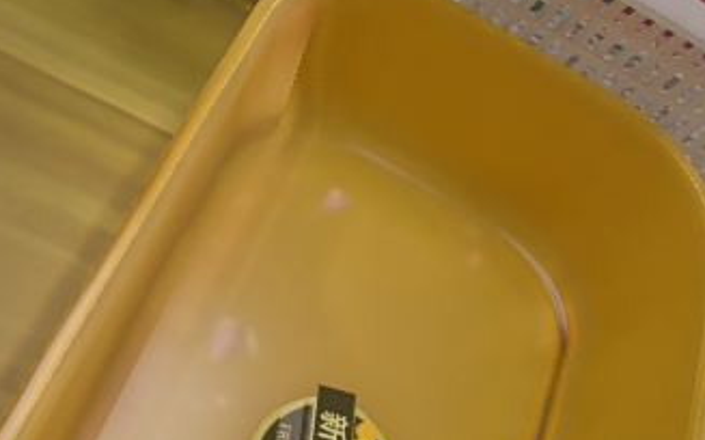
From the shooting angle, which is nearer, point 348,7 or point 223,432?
point 223,432

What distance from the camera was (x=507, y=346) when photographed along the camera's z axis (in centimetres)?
33.7

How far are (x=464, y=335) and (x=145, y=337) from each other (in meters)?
0.105

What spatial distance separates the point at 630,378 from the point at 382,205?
0.320 ft

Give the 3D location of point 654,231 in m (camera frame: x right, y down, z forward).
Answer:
(0.095, 0.004, 0.327)

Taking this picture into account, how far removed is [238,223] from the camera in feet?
1.042

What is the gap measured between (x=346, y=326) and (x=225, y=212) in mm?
51

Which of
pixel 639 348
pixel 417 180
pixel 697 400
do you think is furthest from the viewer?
pixel 417 180

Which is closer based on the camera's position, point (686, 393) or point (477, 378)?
point (686, 393)

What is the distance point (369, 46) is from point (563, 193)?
0.082 meters

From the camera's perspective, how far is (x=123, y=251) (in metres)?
0.225

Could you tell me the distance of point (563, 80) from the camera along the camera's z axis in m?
0.320

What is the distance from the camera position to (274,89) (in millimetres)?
324

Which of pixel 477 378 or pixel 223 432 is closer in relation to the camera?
pixel 223 432

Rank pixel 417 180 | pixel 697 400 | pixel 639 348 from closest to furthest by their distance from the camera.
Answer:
pixel 697 400 < pixel 639 348 < pixel 417 180

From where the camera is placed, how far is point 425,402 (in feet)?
1.025

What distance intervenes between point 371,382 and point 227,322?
0.156 feet

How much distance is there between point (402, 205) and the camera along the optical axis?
0.349m

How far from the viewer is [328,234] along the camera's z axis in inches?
13.00

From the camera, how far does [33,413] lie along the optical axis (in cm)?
20.2

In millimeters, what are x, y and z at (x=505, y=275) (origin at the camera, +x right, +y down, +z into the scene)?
(52, 19, 353)

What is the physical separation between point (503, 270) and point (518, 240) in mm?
15

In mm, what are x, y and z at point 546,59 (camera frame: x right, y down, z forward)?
(59, -49, 319)
